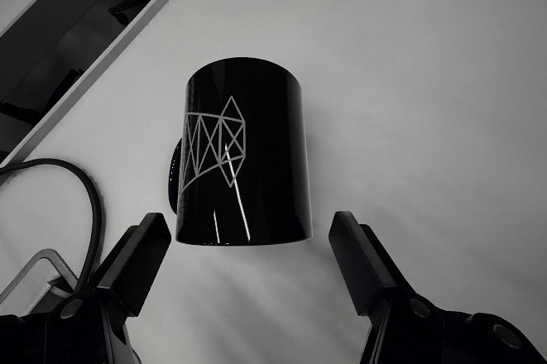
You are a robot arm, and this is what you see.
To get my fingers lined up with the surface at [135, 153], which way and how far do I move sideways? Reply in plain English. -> To line the gripper up with the surface at [135, 153], it needs to move 12.0 cm to the left.
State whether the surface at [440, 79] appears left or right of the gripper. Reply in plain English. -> To grasp the surface at [440, 79], the jaws have to slide right.
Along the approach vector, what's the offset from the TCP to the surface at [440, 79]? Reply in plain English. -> Looking down the gripper's axis, the fingertips are behind the surface at [440, 79] by 10.2 cm.
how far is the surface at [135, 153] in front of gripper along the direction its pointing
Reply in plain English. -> In the pointing direction, the distance still to close between the jaws and the surface at [135, 153] is 9.3 cm.
